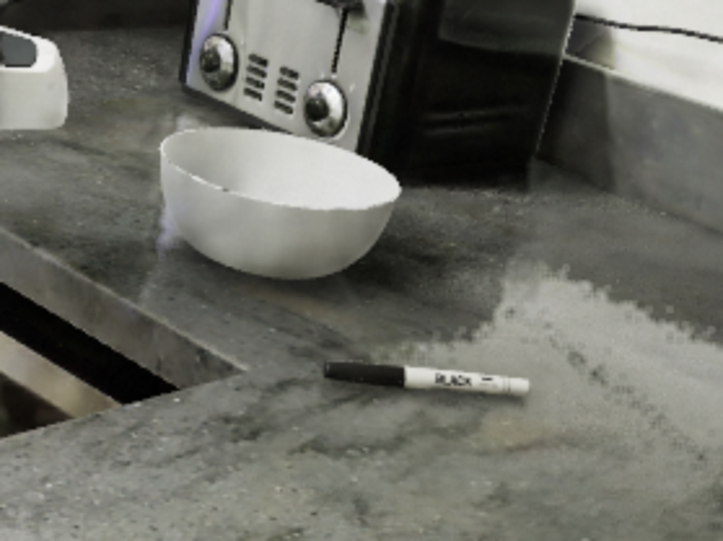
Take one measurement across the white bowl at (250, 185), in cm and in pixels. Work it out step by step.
Physical size ≈ 15.3 cm
Edge pixels: (163, 186), (385, 223)
Apparent size = √((385 − 163)² + (223 − 186)²) = 225 px
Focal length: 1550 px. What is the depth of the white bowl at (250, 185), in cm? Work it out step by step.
Depth = focal length × physical size / apparent size = 1550 × 15.3 / 225 = 105.4 cm
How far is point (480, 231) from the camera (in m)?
1.253
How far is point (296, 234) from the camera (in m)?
1.021
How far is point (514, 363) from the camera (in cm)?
100.5
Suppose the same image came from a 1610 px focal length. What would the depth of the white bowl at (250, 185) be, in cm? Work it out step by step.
Depth = focal length × physical size / apparent size = 1610 × 15.3 / 225 = 109.5 cm
